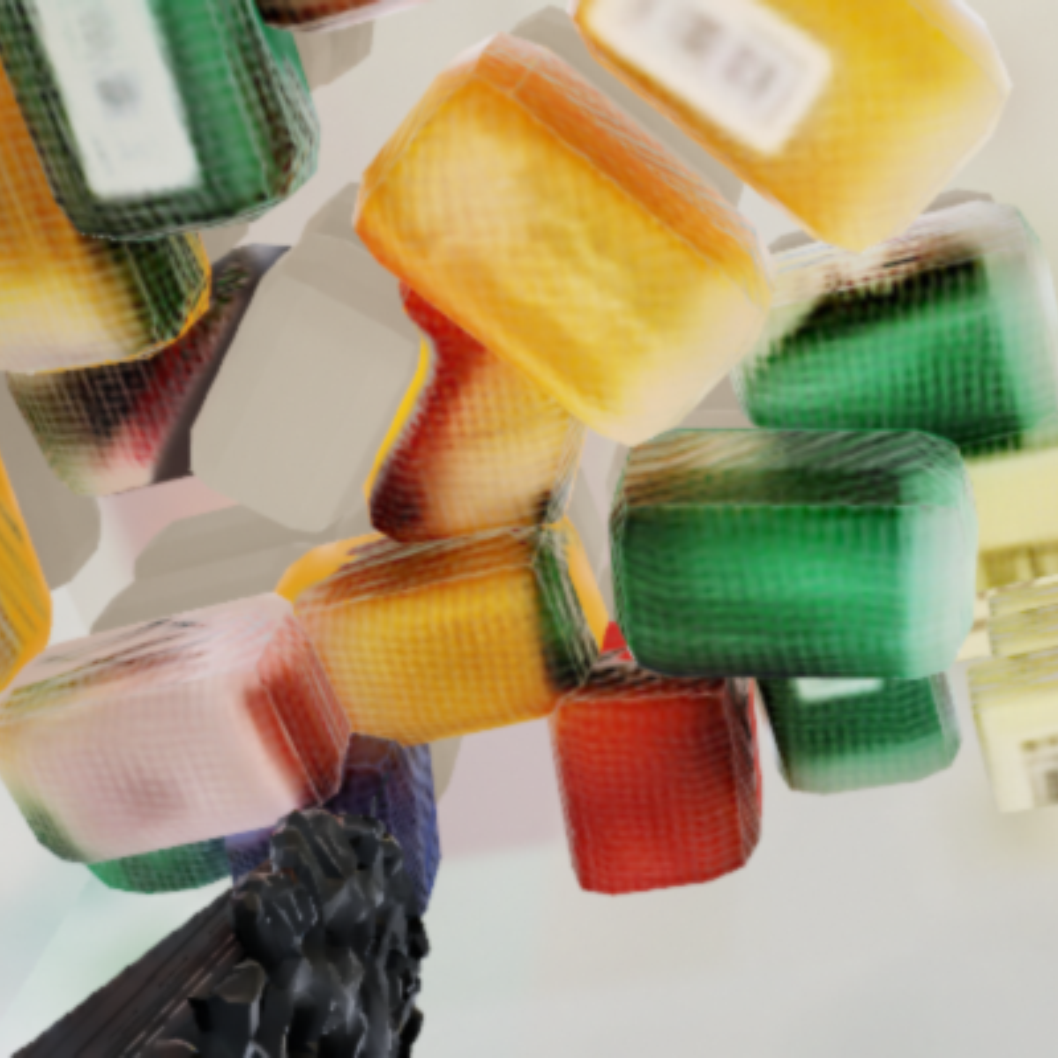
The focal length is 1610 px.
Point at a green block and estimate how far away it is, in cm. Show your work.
Location: (868, 525)
Edges: (611, 554), (976, 554)
Size in the image = 976 - 611 = 365 px
Physical size ~ 3.6 cm
Depth = focal length * physical size / size in the image = 1610 * 3.6 / 365 = 15.9 cm
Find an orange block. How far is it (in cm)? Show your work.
Location: (641, 276)
Edges: (410, 110), (724, 377)
Size in the image = sqrt((724 - 410)**2 + (377 - 110)**2) = 412 px
Physical size ~ 3.7 cm
Depth = focal length * physical size / size in the image = 1610 * 3.7 / 412 = 14.5 cm
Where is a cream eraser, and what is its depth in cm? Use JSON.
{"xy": [1030, 723], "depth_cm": 18.9}
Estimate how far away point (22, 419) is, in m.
0.20
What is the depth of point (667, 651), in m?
0.17
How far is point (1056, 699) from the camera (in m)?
0.19
